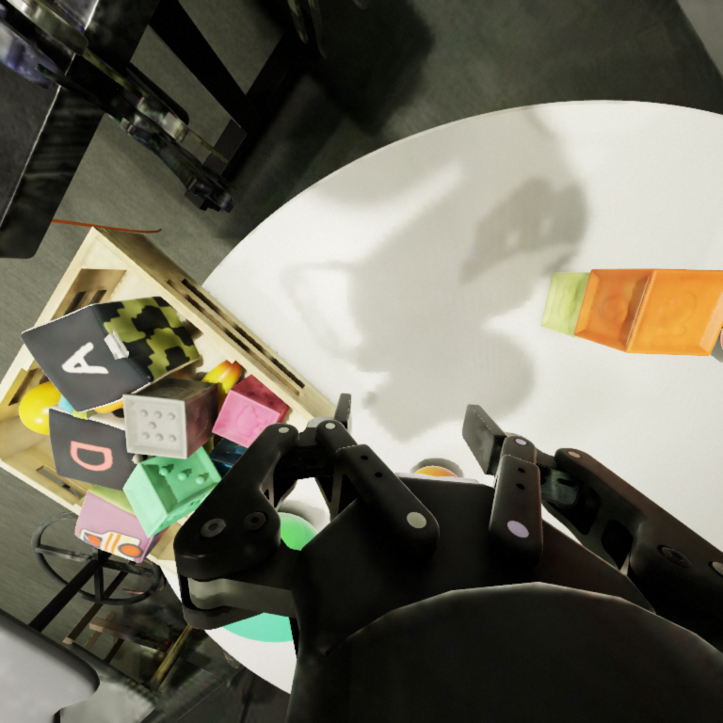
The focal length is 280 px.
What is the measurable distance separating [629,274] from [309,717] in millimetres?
262

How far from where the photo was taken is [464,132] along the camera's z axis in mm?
239

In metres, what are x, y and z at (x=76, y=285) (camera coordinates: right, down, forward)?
(-0.254, -0.067, 0.246)

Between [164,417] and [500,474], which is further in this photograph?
[164,417]

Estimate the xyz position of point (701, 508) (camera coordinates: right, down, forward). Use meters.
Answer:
(0.430, 0.186, 0.349)

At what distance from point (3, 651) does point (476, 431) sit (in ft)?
4.516

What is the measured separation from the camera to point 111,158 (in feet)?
2.951

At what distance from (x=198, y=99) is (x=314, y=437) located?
119.8 cm

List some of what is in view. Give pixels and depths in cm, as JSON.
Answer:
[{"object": "orange cube", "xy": [678, 324], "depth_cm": 18.0}, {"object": "grey block", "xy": [182, 406], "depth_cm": 23.4}, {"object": "swivel chair", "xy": [26, 651], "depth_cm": 74.1}, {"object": "light green cube", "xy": [568, 307], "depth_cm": 24.8}]

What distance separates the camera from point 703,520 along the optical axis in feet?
1.164

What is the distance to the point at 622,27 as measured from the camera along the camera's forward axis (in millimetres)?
752

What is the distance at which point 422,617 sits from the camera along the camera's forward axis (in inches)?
1.46

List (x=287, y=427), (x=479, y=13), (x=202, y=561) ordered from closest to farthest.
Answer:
1. (x=202, y=561)
2. (x=287, y=427)
3. (x=479, y=13)

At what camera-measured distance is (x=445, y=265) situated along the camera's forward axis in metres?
0.273

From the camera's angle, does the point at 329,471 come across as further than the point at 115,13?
No

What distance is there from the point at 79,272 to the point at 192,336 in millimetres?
99

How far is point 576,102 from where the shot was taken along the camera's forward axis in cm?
22.9

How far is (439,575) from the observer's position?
64mm
